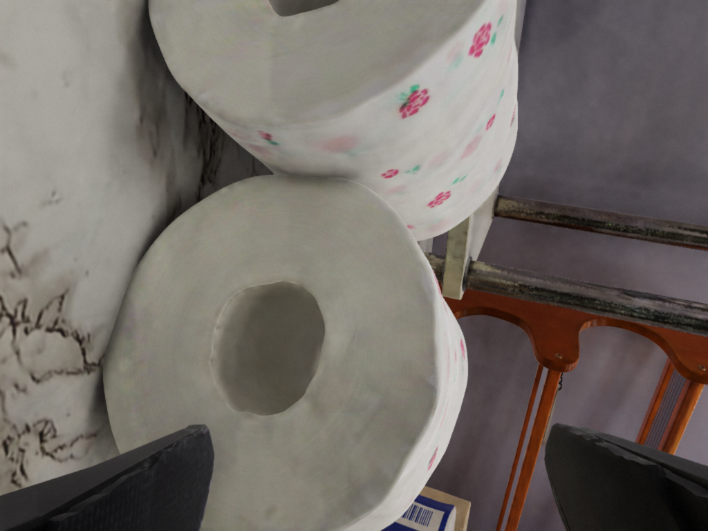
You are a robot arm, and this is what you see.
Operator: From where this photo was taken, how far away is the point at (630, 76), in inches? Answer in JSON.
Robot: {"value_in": 21.1}
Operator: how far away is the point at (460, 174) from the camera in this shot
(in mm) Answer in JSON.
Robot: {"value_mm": 199}
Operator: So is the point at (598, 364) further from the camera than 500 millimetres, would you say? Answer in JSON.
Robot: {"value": true}
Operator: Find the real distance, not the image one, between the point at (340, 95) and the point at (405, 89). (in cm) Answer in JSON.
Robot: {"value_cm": 1.6}
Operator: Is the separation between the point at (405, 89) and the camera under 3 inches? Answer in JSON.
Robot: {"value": false}
